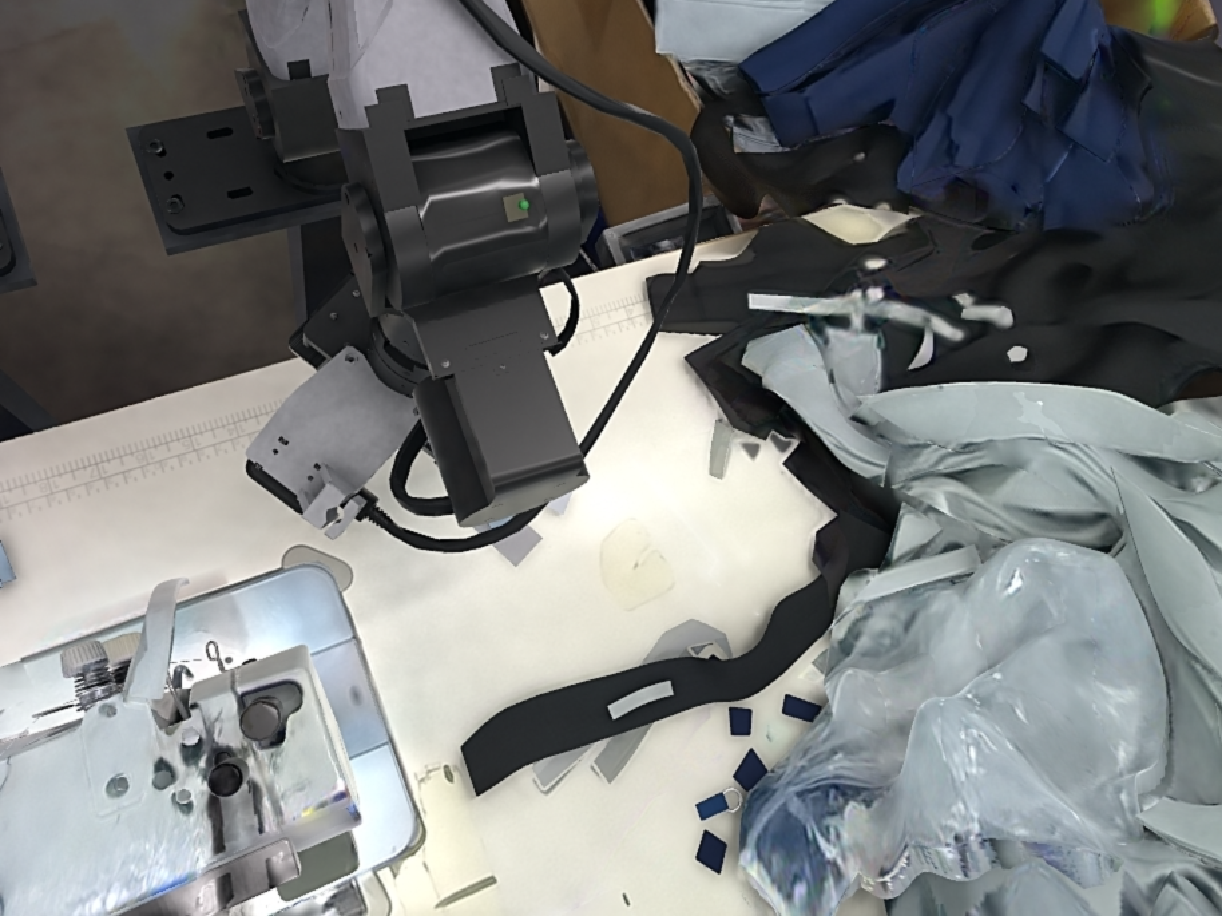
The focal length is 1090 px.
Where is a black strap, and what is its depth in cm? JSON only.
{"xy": [524, 733], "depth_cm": 65.8}
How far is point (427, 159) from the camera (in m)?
0.365
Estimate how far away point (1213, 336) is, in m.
0.800
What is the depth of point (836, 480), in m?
0.756
